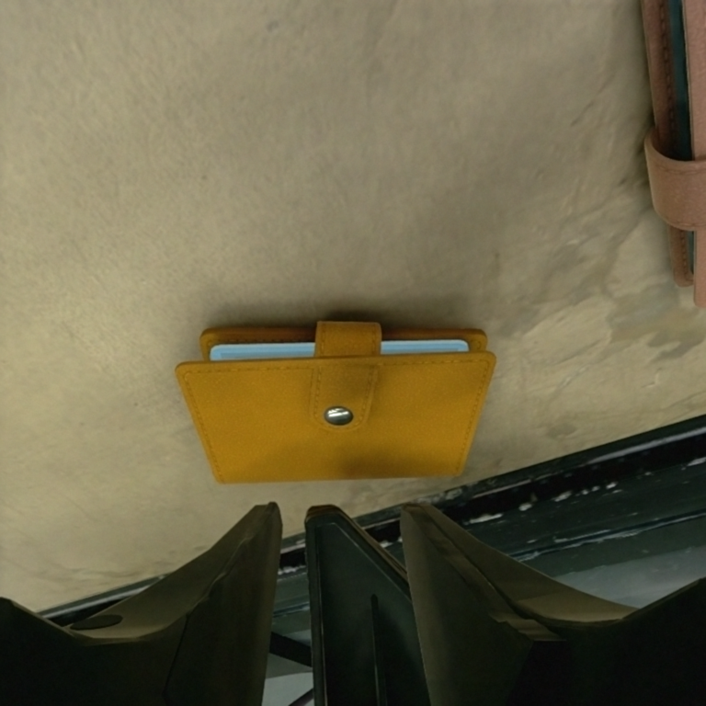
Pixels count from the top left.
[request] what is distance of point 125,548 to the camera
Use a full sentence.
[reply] Point 125,548 has a depth from the camera of 12.0 in.
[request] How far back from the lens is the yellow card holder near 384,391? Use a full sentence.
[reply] Measured from the camera, the yellow card holder near 384,391 is 6.8 in away.
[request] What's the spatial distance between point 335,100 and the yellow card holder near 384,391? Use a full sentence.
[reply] A string stretched from point 335,100 to the yellow card holder near 384,391 would measure 3.6 in.
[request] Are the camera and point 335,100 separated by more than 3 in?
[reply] Yep.
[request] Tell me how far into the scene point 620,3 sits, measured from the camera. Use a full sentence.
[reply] From where the picture was taken, point 620,3 is about 4.4 in away.
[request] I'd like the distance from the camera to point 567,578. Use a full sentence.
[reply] The range from the camera to point 567,578 is 14.2 in.
